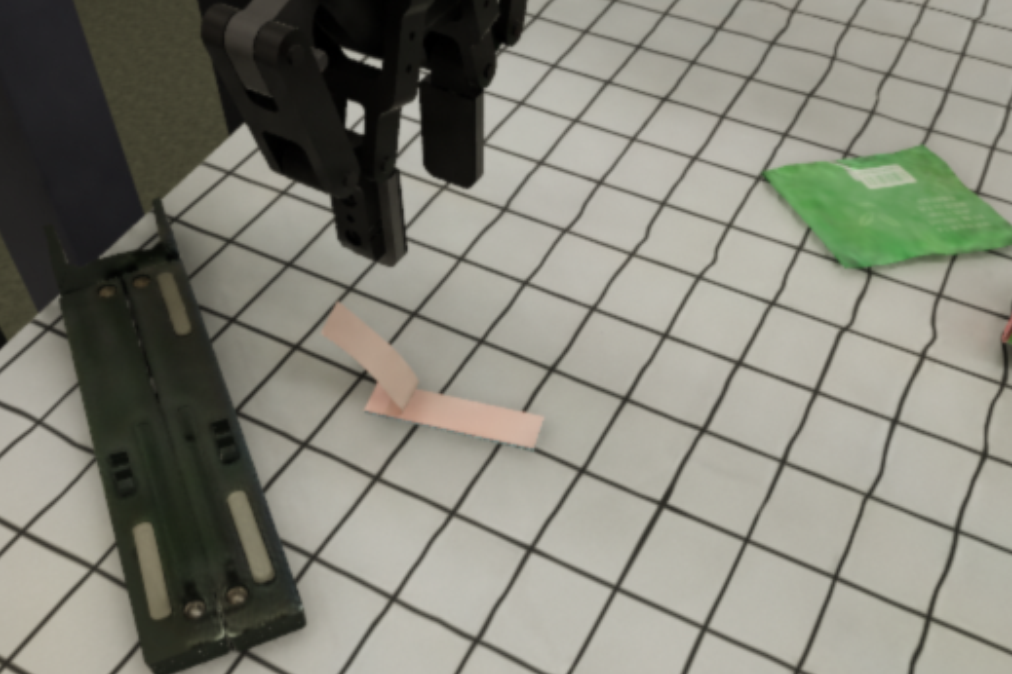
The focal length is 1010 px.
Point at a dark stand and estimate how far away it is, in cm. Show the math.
Position in the image: (176, 449)
Edges: (95, 454), (233, 408)
Size in pixels = √((233 - 95)² + (454 - 408)²) = 145 px
Physical size ≈ 5.9 cm
Depth = focal length × physical size / size in pixels = 1010 × 5.9 / 145 = 41.1 cm
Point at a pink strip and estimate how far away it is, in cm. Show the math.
Position in the image: (342, 334)
Edges: (333, 309), (407, 403)
Size in pixels = √((407 - 333)² + (403 - 309)²) = 120 px
Physical size ≈ 5.3 cm
Depth = focal length × physical size / size in pixels = 1010 × 5.3 / 120 = 44.6 cm
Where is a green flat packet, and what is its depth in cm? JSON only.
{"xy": [837, 193], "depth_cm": 54.8}
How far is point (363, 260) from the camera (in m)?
0.520
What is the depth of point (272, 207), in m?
0.546
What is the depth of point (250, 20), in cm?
24.4
